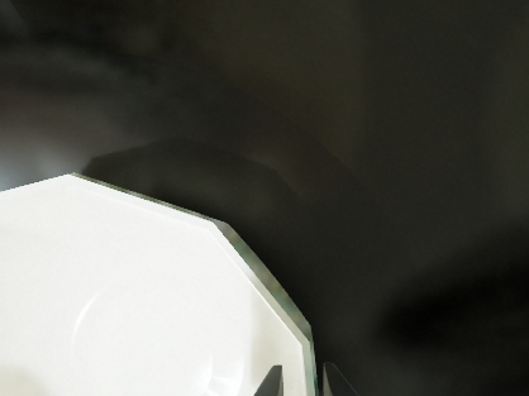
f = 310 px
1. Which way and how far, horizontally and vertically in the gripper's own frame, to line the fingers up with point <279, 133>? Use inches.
left by 0.3 in; up by 3.0 in
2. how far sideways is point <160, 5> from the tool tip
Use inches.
left by 1.6 in
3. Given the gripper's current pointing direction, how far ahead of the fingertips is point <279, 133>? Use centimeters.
3.2 cm
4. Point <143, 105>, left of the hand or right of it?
left
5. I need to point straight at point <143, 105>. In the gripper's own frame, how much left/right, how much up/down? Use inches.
left by 2.2 in; up by 3.3 in
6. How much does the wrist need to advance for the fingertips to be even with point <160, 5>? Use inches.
1.0 in
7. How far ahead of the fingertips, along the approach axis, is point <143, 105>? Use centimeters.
4.2 cm
